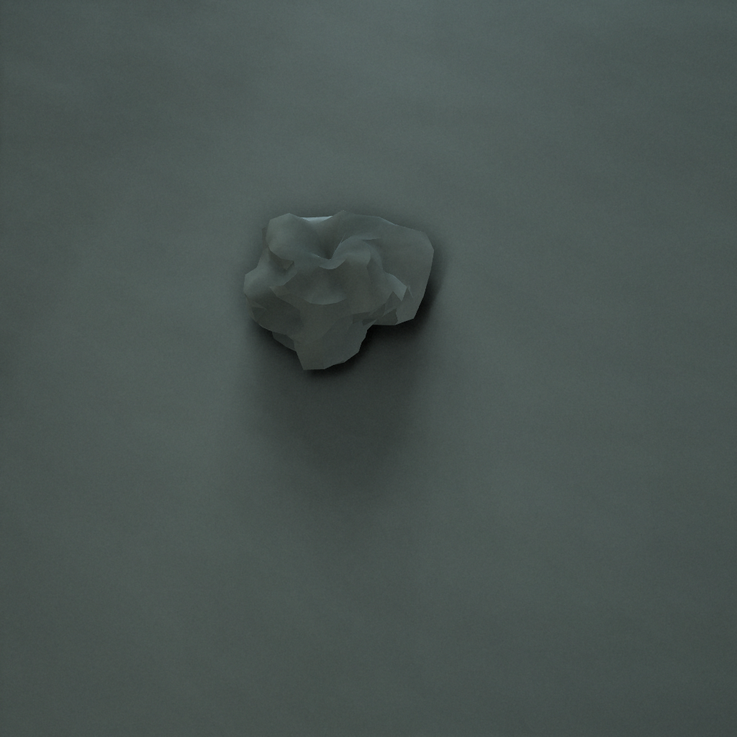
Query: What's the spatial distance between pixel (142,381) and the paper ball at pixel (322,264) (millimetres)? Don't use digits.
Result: Fifty millimetres.
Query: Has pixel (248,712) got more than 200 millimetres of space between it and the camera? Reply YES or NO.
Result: YES.
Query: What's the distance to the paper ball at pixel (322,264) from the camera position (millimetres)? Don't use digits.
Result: Four hundred eighty-eight millimetres.
